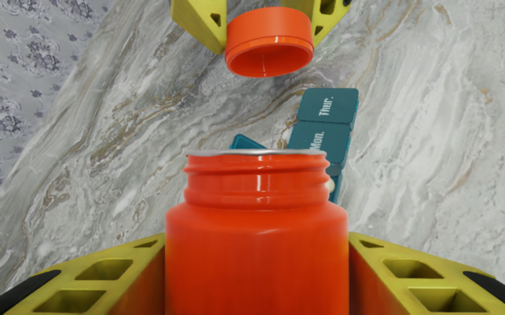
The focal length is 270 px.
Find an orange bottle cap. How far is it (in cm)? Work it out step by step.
Pixel: (252, 41)
Edges: (225, 47), (312, 36)
Size in pixels = sqrt((312 - 225)^2 + (47 - 36)^2) = 88 px
Real size ≈ 4.6 cm
Depth = focal length * real size / size in pixels = 270 * 4.6 / 88 = 14.1 cm
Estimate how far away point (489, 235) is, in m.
0.143
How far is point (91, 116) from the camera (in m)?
0.356
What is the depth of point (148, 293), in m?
0.069
